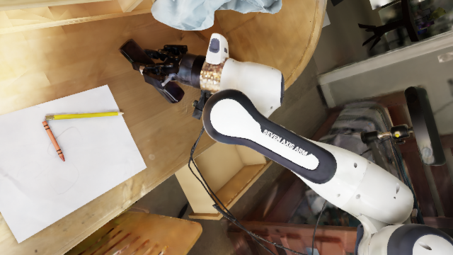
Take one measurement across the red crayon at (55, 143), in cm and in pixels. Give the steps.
Physical size ≈ 8.6 cm
Opposite edges: (43, 121), (64, 161)
Apparent size = sqrt((64 - 43)^2 + (161 - 121)^2) = 45 px
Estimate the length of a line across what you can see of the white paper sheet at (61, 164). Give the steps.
Physical size ≈ 21.4 cm
Opposite edges: (33, 106), (81, 206)
Apparent size = sqrt((81 - 33)^2 + (206 - 106)^2) = 111 px
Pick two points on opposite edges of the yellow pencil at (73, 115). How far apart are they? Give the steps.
Physical size ≈ 16.0 cm
Opposite edges: (44, 118), (123, 112)
Apparent size = sqrt((123 - 44)^2 + (118 - 112)^2) = 79 px
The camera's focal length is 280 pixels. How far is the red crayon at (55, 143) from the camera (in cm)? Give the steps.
Depth = focal length * physical size / apparent size = 280 * 8.6 / 45 = 53.5 cm
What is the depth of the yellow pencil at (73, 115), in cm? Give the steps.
Depth = focal length * physical size / apparent size = 280 * 16.0 / 79 = 56.7 cm
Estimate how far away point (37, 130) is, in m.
0.54
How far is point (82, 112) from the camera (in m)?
0.60
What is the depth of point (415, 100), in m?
0.61
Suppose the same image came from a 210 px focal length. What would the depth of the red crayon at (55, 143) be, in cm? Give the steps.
Depth = focal length * physical size / apparent size = 210 * 8.6 / 45 = 40.1 cm
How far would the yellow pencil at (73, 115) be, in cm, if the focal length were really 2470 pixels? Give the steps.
Depth = focal length * physical size / apparent size = 2470 * 16.0 / 79 = 500.3 cm
